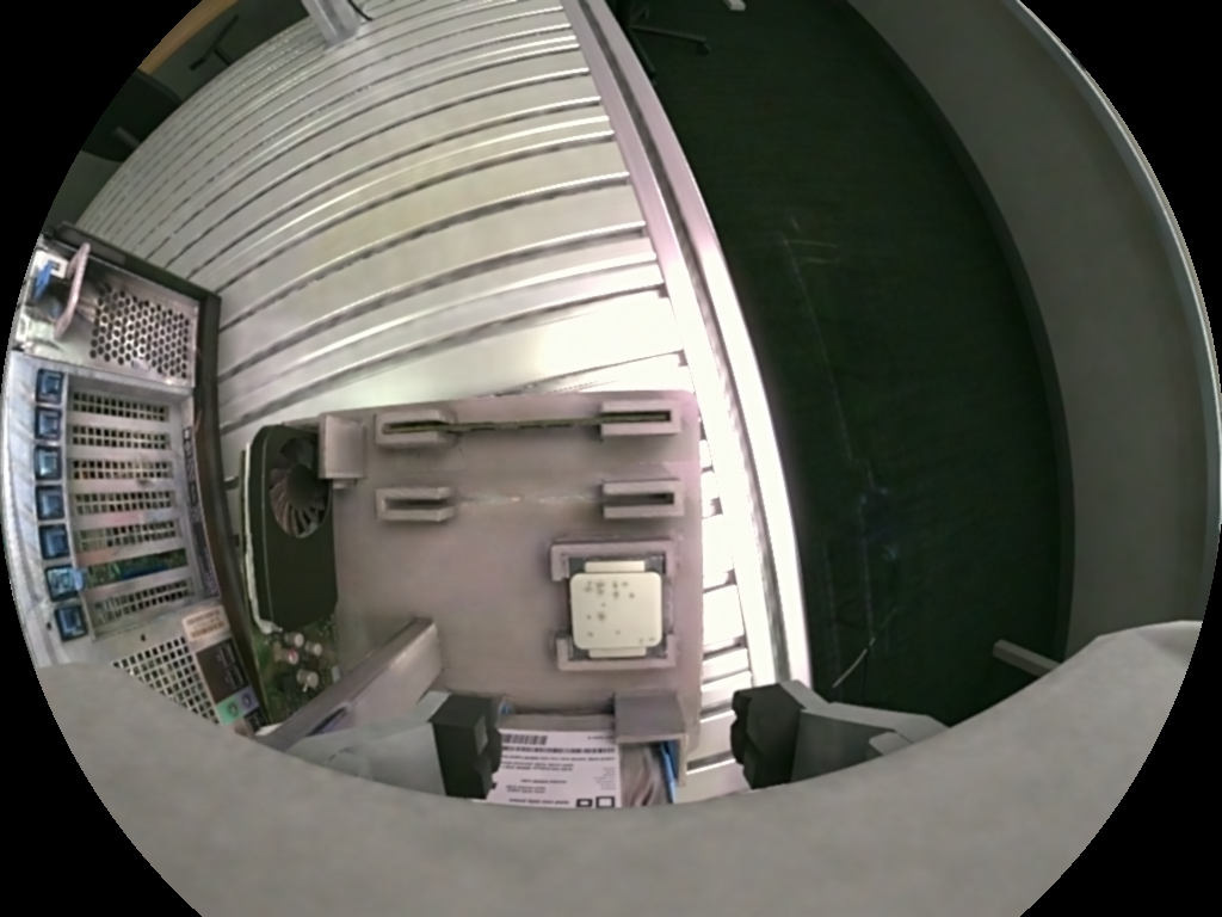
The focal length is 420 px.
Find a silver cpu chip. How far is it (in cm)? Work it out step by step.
Pixel: (606, 609)
Endpoints: (570, 608), (662, 606)
Apparent span = √((662 - 570)² + (608 - 606)²) = 92 px
True span ≈ 4.3 cm
Distance from the camera = focal length × true span / apparent span = 420 × 4.3 / 92 = 19.6 cm
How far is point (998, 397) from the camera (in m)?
1.07
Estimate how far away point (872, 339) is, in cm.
106.4
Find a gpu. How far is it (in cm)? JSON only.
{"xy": [289, 558], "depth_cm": 14.4}
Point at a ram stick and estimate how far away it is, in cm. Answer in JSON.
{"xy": [518, 424], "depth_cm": 18.2}
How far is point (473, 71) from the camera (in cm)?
22.5
